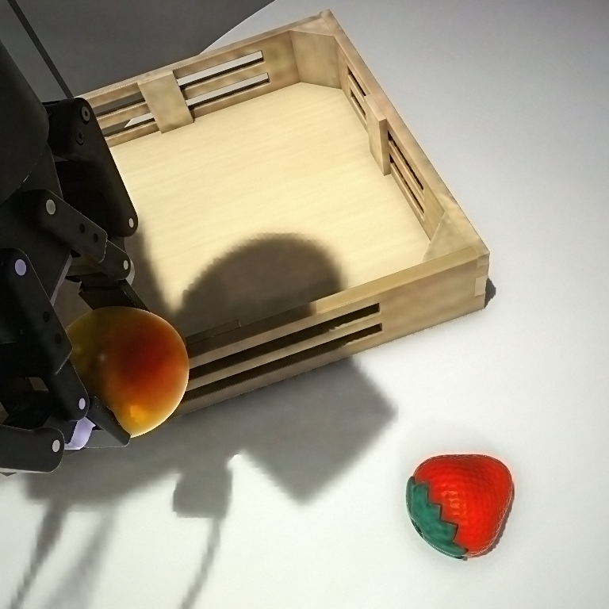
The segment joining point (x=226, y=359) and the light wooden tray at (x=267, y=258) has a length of 9.8 centimeters.
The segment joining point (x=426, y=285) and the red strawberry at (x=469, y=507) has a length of 11.4 centimeters.
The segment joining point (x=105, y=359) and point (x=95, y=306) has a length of 3.9 centimeters.
